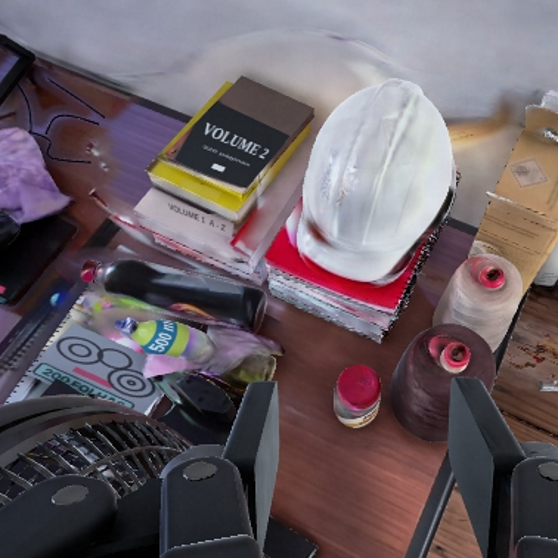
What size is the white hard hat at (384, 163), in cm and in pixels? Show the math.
True size ≈ 27.4 cm
Endpoints: (352, 286), (407, 81)
Size in pixels = √((407 - 352)² + (286 - 81)²) = 212 px
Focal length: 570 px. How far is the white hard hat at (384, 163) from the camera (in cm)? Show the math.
Distance from the camera = focal length · true size / size in pixels = 570 · 27.4 / 212 = 73.7 cm
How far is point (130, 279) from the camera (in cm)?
86.5
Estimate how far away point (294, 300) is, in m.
0.91
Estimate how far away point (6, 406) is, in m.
0.28
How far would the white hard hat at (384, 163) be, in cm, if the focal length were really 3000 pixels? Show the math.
Distance from the camera = focal length · true size / size in pixels = 3000 · 27.4 / 212 = 387.7 cm
